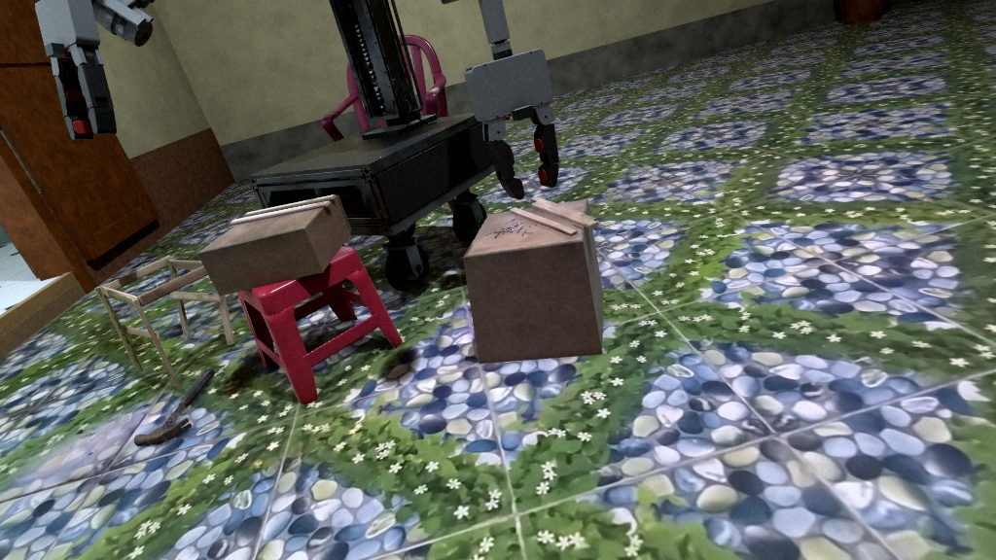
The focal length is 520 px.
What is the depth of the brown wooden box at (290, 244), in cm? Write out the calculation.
Physical size ≈ 32.9 cm
Endpoints: (206, 270), (351, 227)
Size in pixels = sqrt((351 - 206)^2 + (270 - 227)^2) = 151 px
Distance from the camera = focal length * physical size / size in pixels = 520 * 32.9 / 151 = 113.3 cm
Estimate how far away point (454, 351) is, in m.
1.192
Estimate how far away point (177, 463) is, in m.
1.056
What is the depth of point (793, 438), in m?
0.764
